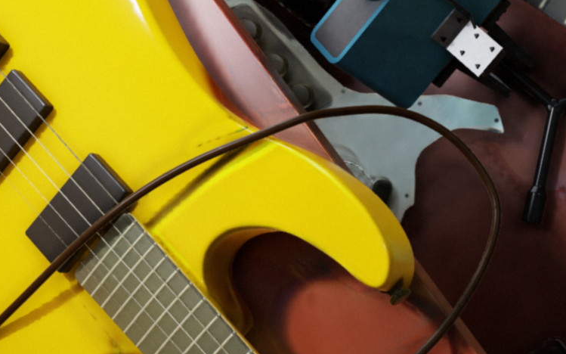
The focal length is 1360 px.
Depth reading at the brown cable at 477,165?
1: 84.8cm
2: 160.2cm
3: 571.3cm
4: 302.5cm
1: 84.8cm
Check: the spot at pixel 365,302 nearer than 140cm to camera?
1: No
2: Yes
2: Yes
What's the depth of the spot at pixel 453,168 in this frame?
1: 110.2cm
2: 176.6cm
1: 110.2cm
Compared with the spot at pixel 338,115, is the spot at pixel 530,125 closer to the camera?
1: Yes
2: No
2: No
